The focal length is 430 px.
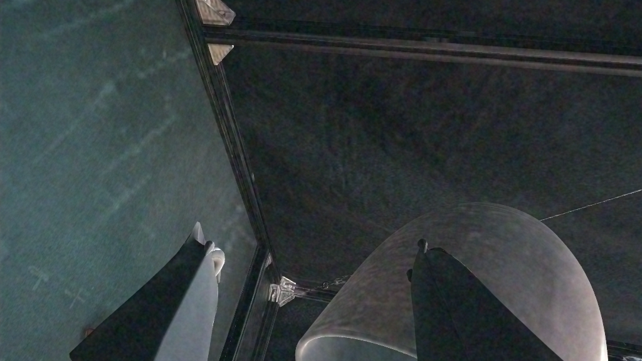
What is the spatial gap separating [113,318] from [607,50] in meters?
0.406

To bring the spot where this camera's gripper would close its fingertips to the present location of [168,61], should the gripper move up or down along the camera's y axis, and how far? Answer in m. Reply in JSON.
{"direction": "up", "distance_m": 0.127}

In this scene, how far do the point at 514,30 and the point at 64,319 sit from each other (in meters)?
0.438

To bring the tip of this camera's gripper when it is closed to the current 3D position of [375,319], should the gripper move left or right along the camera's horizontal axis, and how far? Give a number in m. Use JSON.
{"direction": "right", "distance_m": 0.021}

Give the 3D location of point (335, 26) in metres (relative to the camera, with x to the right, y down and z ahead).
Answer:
(0.014, -0.141, 0.391)

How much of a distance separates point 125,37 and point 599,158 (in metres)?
0.487

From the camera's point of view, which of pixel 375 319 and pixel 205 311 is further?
pixel 375 319

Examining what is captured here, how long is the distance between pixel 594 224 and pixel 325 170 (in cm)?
36.5

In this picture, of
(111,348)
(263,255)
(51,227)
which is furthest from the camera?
(263,255)

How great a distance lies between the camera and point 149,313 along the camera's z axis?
0.069 meters

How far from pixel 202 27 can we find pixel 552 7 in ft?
1.027

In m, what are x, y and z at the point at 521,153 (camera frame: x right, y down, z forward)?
(0.232, -0.031, 0.493)

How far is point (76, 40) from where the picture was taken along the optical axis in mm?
281

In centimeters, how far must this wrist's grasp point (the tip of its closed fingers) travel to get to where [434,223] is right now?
11.7

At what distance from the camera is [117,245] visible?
0.353 m

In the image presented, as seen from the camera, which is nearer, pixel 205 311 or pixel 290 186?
pixel 205 311

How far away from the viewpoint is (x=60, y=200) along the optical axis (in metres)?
0.286

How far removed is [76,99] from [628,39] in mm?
441

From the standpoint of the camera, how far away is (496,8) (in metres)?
0.380

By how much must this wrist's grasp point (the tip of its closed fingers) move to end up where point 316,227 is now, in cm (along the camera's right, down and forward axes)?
(-0.7, 6.3, 63.0)

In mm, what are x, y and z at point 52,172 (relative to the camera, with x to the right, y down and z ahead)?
(-174, -5, 276)

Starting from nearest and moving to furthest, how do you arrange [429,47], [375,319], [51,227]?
[375,319] → [51,227] → [429,47]

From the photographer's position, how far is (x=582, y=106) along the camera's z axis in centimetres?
42.7

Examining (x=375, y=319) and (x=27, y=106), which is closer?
(x=375, y=319)

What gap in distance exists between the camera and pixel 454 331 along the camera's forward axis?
0.213ft

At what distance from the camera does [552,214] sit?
0.573 m

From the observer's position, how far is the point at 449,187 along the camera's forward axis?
1.881 feet
